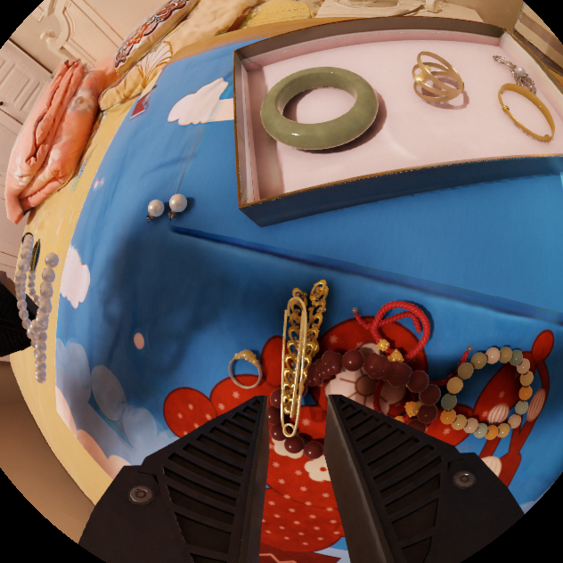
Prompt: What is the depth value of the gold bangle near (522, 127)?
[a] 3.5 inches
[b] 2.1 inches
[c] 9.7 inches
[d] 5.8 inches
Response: a

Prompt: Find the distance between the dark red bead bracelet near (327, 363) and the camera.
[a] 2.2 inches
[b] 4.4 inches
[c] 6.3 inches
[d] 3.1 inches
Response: b

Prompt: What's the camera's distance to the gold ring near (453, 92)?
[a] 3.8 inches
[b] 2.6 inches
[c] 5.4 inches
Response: a

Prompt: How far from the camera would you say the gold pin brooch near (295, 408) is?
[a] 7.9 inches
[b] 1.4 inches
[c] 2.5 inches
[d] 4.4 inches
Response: d

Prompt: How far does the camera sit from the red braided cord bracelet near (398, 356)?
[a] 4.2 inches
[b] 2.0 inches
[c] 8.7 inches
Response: a

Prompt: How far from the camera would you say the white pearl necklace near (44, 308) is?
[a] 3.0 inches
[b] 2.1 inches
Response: a

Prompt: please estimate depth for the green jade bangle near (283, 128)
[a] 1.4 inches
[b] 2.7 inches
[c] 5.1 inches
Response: c

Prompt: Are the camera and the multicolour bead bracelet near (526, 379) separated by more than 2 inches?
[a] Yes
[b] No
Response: a

